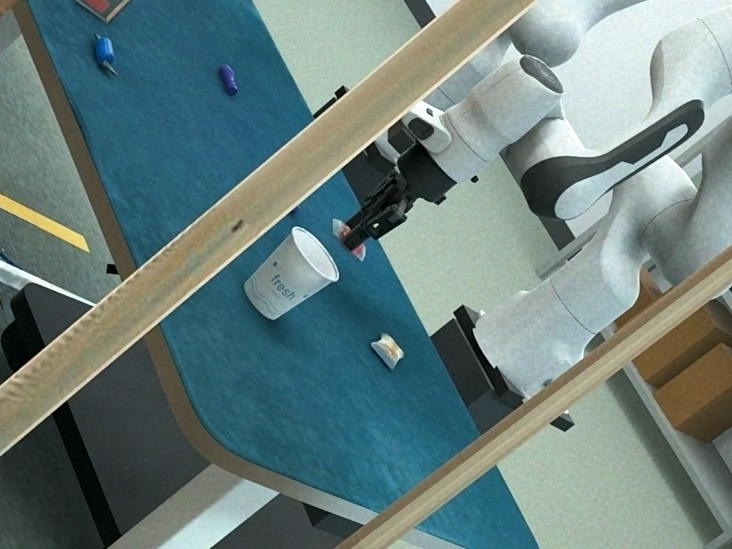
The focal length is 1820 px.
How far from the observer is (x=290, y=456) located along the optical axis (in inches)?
76.78

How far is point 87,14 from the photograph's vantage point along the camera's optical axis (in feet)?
7.712

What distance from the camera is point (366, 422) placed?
2188 millimetres

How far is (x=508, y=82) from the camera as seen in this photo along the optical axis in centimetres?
228.7

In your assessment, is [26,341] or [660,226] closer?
[660,226]

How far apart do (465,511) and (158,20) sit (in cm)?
83.1

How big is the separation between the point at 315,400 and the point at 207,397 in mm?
249

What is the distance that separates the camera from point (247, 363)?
6.626 ft

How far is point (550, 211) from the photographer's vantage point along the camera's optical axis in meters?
2.321

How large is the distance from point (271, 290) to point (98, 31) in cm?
45.4

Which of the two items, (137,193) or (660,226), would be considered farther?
(660,226)

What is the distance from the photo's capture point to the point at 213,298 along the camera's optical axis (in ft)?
6.770

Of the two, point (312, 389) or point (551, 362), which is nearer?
point (312, 389)

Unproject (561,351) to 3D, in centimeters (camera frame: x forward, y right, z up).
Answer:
(269.9, 29.0, -11.5)

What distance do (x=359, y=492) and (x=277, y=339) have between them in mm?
219

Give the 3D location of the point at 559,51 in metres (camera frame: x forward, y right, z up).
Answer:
(2.871, 0.304, 0.352)

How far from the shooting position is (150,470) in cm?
293.8
